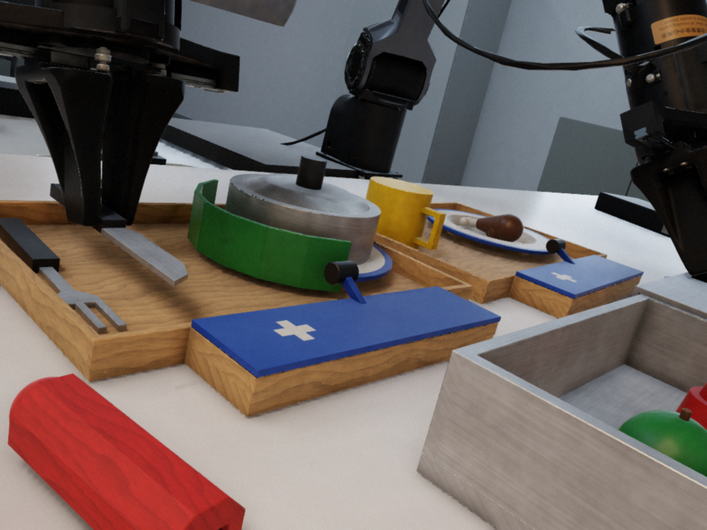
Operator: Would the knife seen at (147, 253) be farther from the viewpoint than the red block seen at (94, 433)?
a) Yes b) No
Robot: a)
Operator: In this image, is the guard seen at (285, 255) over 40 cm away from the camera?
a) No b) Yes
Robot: a)
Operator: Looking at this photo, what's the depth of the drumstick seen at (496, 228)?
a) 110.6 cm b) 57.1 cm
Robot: b)
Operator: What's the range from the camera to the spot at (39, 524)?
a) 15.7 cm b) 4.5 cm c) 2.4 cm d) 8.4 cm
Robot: a)
